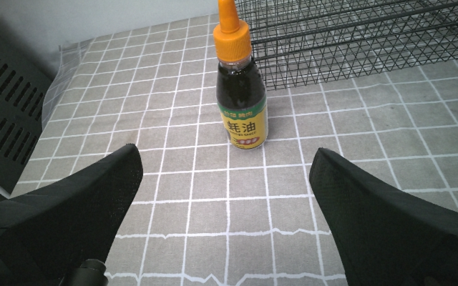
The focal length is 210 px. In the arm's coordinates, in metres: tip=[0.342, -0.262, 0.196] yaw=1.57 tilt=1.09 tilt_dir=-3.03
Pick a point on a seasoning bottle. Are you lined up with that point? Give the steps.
Seasoning bottle: at (244, 91)
Going straight down, the gripper lands at: (249, 219)
Offset right in the image ≈ 0.007 m (as if seen from straight overhead; perspective puts the point's pixel left of the landing spot)
Offset up in the image ≈ 0.095 m
Image right, in the arm's axes = (cos(yaw), sin(yaw)) = (cos(1.57), sin(1.57)) = (0.001, 1.000)
Image up, in the arm's axes = (-sin(yaw), cos(yaw)) = (-1.000, 0.001)
Move = offset right · image right + offset up · image up = 0.007 · (0.001, 1.000) + 0.095 · (-1.000, 0.001) = (-0.095, 0.007) m
Goal = tip + move = (0.342, -0.262) + (-0.095, 0.007) = (0.247, -0.255) m
Distance to move = √((-0.095)² + 0.007²) = 0.095 m
Lined up (within 0.02 m)? 0.095 ≥ 0.02, so no
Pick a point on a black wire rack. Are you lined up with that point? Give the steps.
Black wire rack: at (437, 7)
Going straight down, the gripper lands at: (249, 219)
Offset right in the image ≈ 0.191 m
Offset up in the image ≈ 0.162 m
Image right, in the arm's axes = (cos(yaw), sin(yaw)) = (cos(1.57), sin(1.57)) = (0.001, 1.000)
Image up, in the arm's axes = (-sin(yaw), cos(yaw)) = (-1.000, 0.001)
Move = offset right · image right + offset up · image up = 0.191 · (0.001, 1.000) + 0.162 · (-1.000, 0.001) = (-0.162, 0.191) m
Goal = tip + move = (0.342, -0.262) + (-0.162, 0.191) = (0.180, -0.071) m
Distance to move = √((-0.162)² + 0.191²) = 0.250 m
Lined up (within 0.02 m)? 0.250 ≥ 0.02, so no
